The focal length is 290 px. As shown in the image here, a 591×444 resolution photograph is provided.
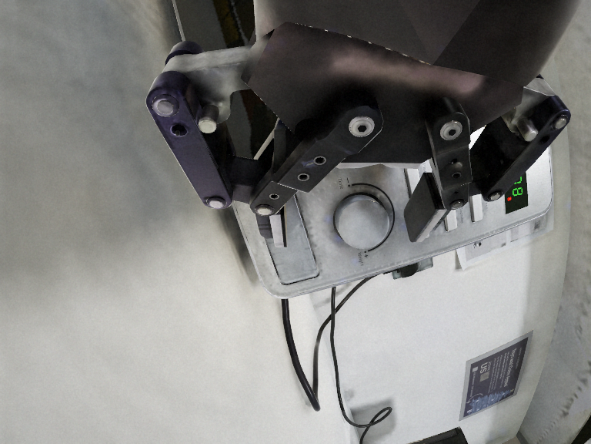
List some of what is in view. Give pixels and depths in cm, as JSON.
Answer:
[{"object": "black power cable", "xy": [286, 324], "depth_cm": 27.2}, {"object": "power cord", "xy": [346, 418], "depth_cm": 51.1}]

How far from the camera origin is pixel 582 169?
41.6 cm

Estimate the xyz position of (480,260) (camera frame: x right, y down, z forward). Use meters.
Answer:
(0.386, 0.081, 0.525)

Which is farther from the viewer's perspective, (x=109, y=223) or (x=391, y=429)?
(x=391, y=429)

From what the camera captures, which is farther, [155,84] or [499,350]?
[499,350]

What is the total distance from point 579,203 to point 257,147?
0.73 meters

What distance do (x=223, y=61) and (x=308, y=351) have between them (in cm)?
37.3

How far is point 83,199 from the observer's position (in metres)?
0.07

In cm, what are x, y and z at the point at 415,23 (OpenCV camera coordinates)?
(1.6, -2.6, 3.1)

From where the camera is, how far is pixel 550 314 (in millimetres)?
576

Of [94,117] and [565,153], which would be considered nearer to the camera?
[94,117]

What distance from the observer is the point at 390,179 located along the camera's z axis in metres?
0.17

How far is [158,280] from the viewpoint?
102 mm

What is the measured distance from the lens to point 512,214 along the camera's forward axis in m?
0.18

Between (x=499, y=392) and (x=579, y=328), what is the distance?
1.095 ft

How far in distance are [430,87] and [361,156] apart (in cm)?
3.3

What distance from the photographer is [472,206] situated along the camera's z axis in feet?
0.57

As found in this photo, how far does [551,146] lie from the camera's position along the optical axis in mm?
447
